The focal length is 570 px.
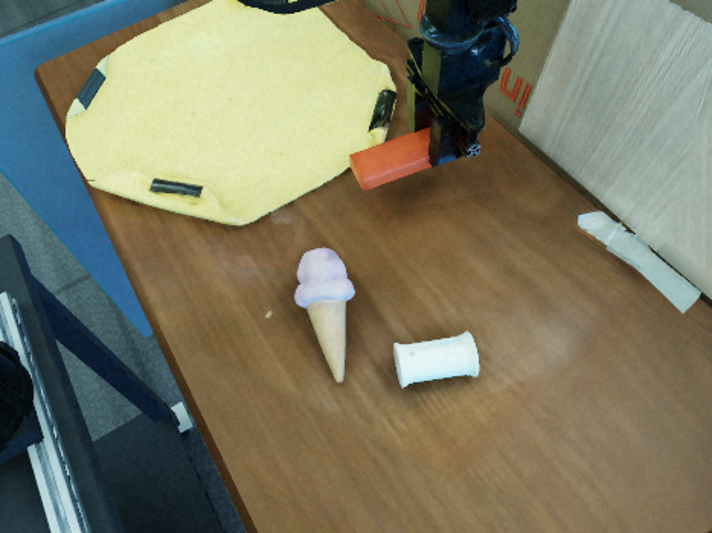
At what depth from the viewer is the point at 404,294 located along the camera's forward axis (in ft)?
1.39

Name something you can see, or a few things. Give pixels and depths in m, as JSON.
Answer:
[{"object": "orange block", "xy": [391, 157], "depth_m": 0.441}, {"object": "white spool", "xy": [430, 364], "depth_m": 0.368}, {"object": "yellow cloth", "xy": [188, 130], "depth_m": 0.523}]

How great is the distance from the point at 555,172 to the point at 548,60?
8.9 centimetres

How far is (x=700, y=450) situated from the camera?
1.182 feet

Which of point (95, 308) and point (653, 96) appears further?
point (95, 308)

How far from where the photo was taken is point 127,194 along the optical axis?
1.567 ft

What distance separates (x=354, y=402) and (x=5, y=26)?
204.5 centimetres

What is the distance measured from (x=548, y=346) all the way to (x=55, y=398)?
390mm

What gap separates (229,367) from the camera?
399 millimetres

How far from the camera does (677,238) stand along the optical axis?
41.0cm

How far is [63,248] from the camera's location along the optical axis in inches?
52.15

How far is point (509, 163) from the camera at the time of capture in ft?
1.59

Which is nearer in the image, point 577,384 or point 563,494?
point 563,494

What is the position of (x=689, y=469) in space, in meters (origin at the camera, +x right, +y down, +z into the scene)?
(0.196, 0.121, 0.354)

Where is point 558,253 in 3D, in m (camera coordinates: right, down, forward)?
(0.149, -0.010, 0.437)

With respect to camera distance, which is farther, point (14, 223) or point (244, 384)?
point (14, 223)

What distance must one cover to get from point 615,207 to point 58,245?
1.27 meters

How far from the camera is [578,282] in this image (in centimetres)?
42.3
